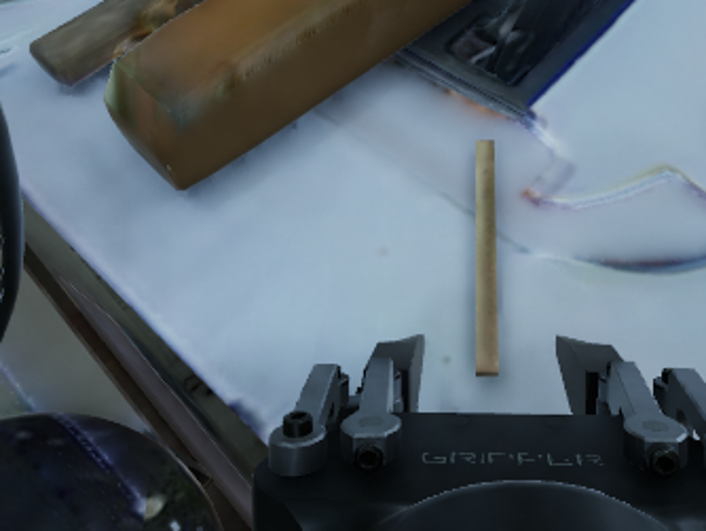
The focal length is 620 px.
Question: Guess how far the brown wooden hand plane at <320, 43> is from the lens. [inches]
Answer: about 11.1 in

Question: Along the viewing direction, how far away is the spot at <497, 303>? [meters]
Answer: about 0.256 m

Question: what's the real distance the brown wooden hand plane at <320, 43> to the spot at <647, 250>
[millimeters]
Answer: about 174 mm

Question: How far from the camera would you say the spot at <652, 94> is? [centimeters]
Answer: about 29.3 cm

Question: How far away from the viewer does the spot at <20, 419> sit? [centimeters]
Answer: about 46.0 cm

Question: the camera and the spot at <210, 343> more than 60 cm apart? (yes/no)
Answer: no

